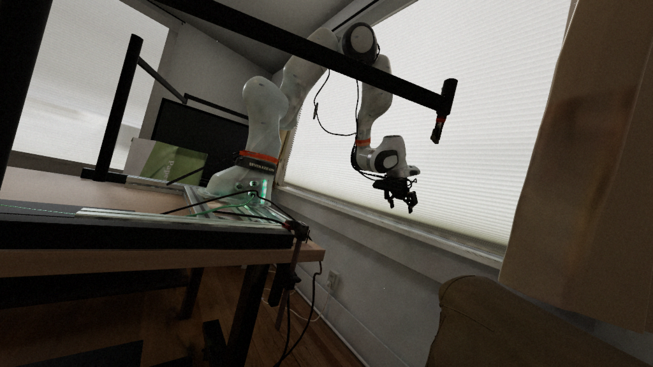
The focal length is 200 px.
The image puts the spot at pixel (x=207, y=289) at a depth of 137 centimetres.
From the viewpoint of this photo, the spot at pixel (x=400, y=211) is 101 centimetres away.
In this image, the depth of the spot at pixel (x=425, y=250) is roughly 89 centimetres.
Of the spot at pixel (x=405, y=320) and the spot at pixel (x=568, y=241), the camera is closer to the spot at pixel (x=568, y=241).
